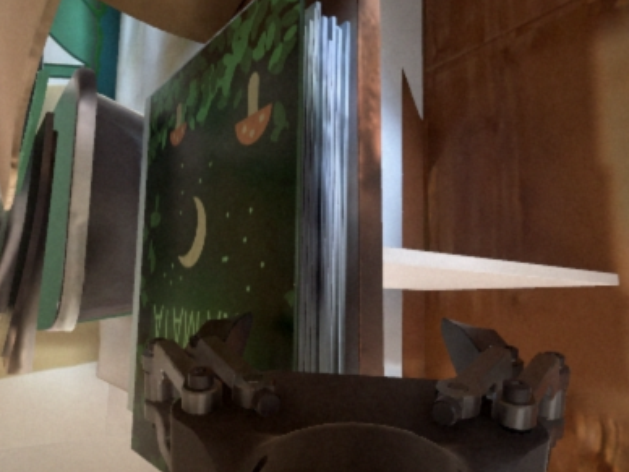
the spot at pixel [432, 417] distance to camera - 0.124 metres
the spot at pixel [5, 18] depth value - 0.210 metres
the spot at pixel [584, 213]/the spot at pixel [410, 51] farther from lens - the spot at pixel [410, 51]
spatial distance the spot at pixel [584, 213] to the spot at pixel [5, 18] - 0.905 metres
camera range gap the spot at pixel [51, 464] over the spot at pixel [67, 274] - 0.318 metres
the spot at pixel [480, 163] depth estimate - 1.069 metres
